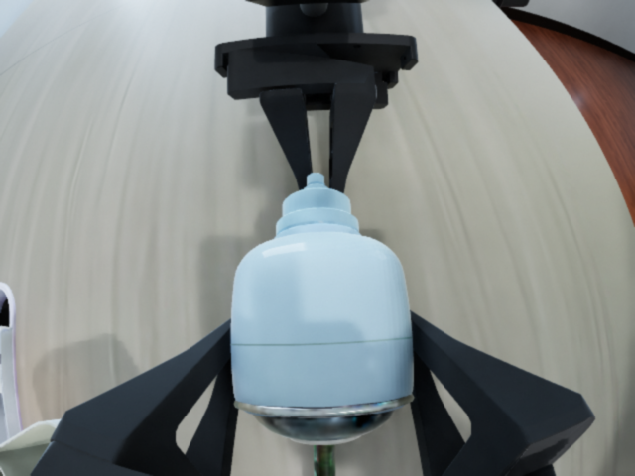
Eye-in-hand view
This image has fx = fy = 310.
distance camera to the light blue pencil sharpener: 7.8 cm.
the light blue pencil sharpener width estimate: 5.4 cm.
